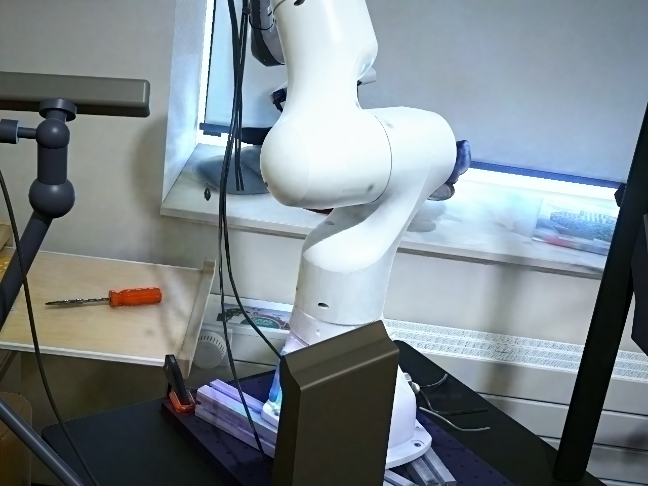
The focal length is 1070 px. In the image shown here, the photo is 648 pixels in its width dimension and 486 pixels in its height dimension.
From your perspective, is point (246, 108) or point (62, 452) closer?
point (62, 452)

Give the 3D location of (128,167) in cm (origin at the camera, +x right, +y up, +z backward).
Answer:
(-36.1, 14.0, -199.0)

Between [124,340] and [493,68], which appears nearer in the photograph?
[124,340]

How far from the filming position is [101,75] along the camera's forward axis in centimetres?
192.7

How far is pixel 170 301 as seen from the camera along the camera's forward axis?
182.2 centimetres

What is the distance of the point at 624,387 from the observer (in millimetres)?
1961

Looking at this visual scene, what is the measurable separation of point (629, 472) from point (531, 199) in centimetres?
60.5

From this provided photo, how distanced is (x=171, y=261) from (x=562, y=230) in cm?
77.1

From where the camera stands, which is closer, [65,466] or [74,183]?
[65,466]

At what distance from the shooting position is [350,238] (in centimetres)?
126.4

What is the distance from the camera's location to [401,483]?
4.075 feet

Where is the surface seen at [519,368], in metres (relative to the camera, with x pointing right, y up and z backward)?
(0.356, -0.229, -1.959)

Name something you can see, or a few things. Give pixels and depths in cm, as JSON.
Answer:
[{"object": "colourful magazine", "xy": [568, 226], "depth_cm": 216.0}, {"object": "orange screwdriver", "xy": [149, 295], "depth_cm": 178.9}]

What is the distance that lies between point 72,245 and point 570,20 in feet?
3.597

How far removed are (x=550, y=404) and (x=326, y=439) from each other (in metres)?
1.000

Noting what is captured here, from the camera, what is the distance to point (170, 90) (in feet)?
6.373

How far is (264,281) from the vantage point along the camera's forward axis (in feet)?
6.757

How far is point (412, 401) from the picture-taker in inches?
51.06
